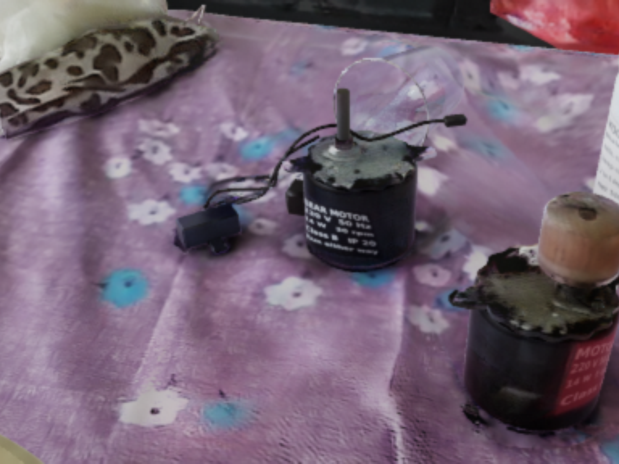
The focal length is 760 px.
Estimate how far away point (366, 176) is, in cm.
38.3
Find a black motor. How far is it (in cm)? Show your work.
Location: (342, 189)
Opposite edges: (307, 154), (414, 227)
Span in pixels = √((414 − 307)² + (227 − 154)²) = 130 px
Physical span ≈ 6.9 cm
Distance = focal length × physical span ÷ span in pixels = 760 × 6.9 ÷ 130 = 40.3 cm
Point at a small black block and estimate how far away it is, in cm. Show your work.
Location: (208, 227)
Opposite edges: (180, 240), (239, 223)
Span in pixels = √((239 − 180)² + (240 − 223)²) = 61 px
Physical span ≈ 3.3 cm
Distance = focal length × physical span ÷ span in pixels = 760 × 3.3 ÷ 61 = 41.1 cm
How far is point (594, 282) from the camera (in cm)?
29.1
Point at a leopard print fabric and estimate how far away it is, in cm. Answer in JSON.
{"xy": [52, 79], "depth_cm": 52.2}
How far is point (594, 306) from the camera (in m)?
0.300
